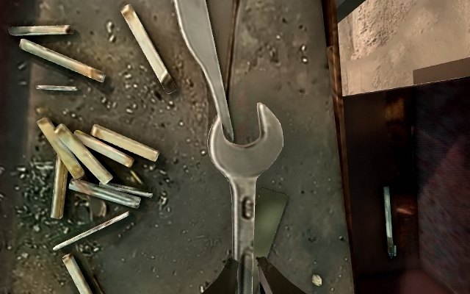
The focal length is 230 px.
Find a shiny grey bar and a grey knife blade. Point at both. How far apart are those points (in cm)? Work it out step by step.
Shiny grey bar: at (80, 185), depth ~ 17.8 cm
Grey knife blade: at (200, 50), depth ~ 16.8 cm
Difference across the image ~ 13.7 cm
Depth difference = 17.8 - 16.8 = 1.0 cm
Total distance = sqrt(difference across the image**2 + depth difference**2) = sqrt(13.7**2 + 1.0**2) = 13.7 cm
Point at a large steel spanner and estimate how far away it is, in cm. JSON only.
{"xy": [230, 156], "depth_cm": 11.6}
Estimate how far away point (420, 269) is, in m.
0.44
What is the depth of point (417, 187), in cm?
41.6
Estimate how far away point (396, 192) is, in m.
0.42
